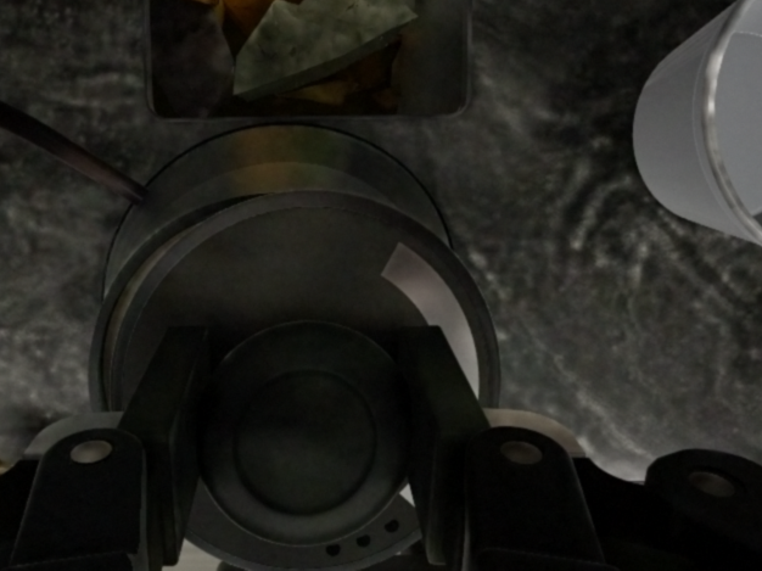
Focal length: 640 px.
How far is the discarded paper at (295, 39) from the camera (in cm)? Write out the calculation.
Physical span ≈ 12.2 cm
Opposite edges: (236, 62), (399, 1)
Span in pixels = √((399 - 236)² + (62 - 1)²) = 174 px
Depth = focal length × physical span / span in pixels = 640 × 12.2 / 174 = 44.9 cm
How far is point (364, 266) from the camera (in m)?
0.12
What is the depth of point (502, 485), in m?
0.07
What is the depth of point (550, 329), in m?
0.30
